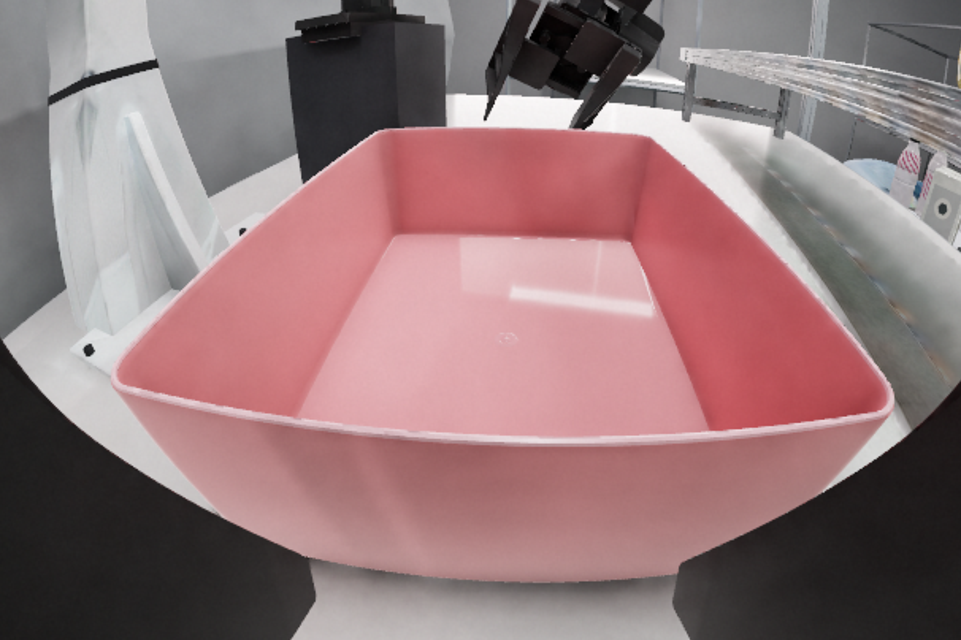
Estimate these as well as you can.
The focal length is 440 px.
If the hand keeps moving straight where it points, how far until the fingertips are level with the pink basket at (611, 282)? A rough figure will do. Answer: About 10 in
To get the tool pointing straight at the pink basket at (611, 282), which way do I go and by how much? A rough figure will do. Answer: 3 in to the right, 3 in up
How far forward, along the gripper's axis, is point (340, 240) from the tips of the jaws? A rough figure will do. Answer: About 8 in
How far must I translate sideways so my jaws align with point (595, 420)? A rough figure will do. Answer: 2 in to the right
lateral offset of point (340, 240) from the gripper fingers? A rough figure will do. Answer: 4 in to the left
